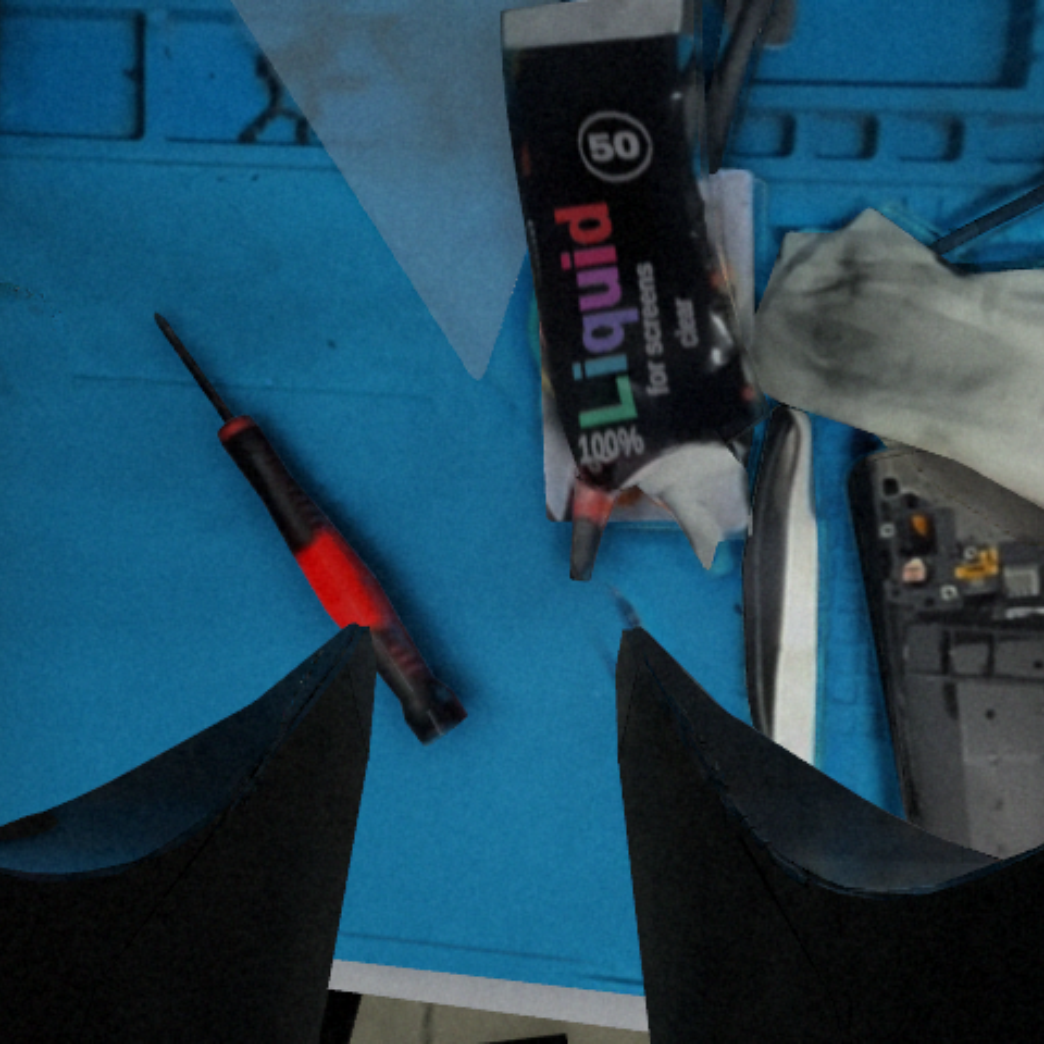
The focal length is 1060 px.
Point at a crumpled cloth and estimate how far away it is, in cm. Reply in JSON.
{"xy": [1008, 375], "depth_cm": 26.4}
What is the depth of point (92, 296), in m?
0.300
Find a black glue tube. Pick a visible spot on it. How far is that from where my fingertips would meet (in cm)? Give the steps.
Where the fingertips would meet: at (493, 616), depth: about 14.5 cm
Black glue tube: at (673, 333), depth: about 26.5 cm
Forward = object depth - fingertip depth = 26.5 - 14.5 = 12.0 cm
Right of the fingertips: about 4.1 cm
Down from the fingertips: about -6.0 cm
Straight-line distance = sqrt(forward^2 + right^2 + down^2) = sqrt(12.0^2 + 4.1^2 + (-6.0)^2) = 14.0 cm
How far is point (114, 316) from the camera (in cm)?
30.0
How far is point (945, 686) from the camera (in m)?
0.279
